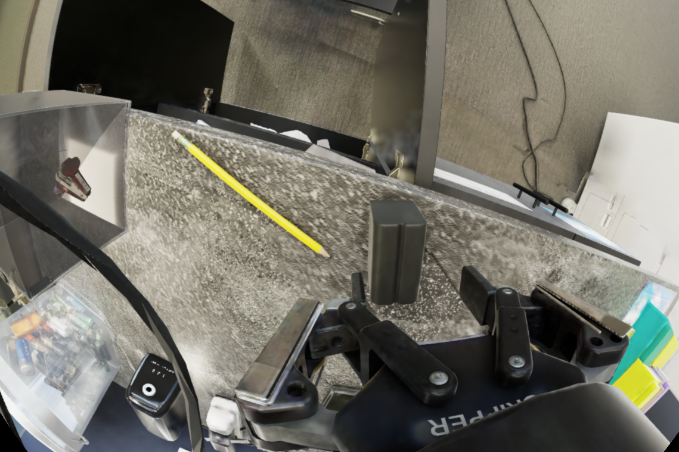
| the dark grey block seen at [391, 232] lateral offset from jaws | Left: 1 centimeter |
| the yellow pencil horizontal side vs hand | Left |
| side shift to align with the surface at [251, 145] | Left: 12 centimeters |
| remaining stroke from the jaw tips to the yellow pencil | 7 centimeters |
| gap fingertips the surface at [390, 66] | 44 centimeters |
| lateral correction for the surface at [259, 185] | Left |
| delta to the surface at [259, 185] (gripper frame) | Left: 12 centimeters; up: 5 centimeters; forward: 8 centimeters |
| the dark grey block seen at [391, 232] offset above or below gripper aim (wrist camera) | Up: 2 centimeters |
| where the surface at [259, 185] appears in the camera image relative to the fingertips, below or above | Above |
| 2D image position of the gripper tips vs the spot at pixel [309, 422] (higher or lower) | Higher |
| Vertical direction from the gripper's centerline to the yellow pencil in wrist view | Up |
